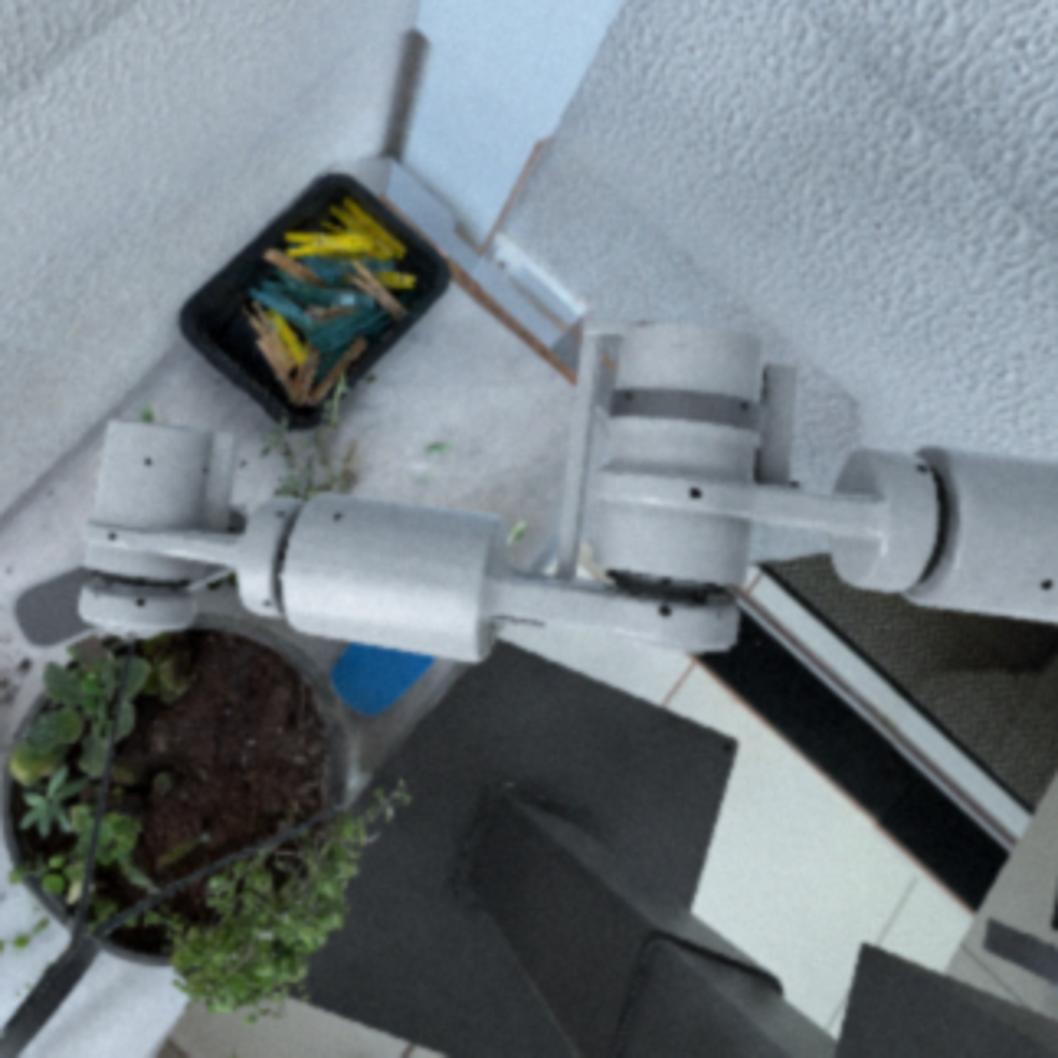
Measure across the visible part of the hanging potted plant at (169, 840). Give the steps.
Real size ≈ 26.4 cm
Edges: (3, 828), (359, 854)
Size in pixels = √((359 − 3)² + (854 − 828)²) = 357 px
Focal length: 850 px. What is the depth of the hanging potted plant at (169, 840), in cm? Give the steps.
Depth = focal length × real size / size in pixels = 850 × 26.4 / 357 = 62.9 cm
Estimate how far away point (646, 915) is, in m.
0.79
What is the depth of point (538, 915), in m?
0.97
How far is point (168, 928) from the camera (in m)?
0.65
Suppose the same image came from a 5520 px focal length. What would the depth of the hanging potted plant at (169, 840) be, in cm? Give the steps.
Depth = focal length × real size / size in pixels = 5520 × 26.4 / 357 = 408.2 cm
